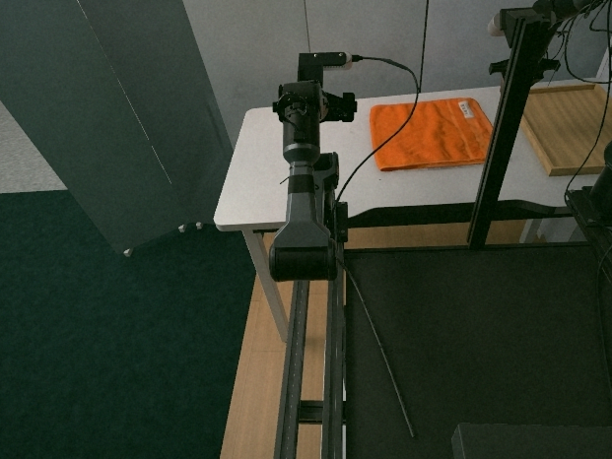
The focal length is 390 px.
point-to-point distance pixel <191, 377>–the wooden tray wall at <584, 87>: 1.70 meters
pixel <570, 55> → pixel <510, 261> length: 0.99 meters
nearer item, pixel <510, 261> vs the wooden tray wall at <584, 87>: pixel <510, 261>
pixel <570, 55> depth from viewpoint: 1.35 meters
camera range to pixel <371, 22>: 1.33 meters
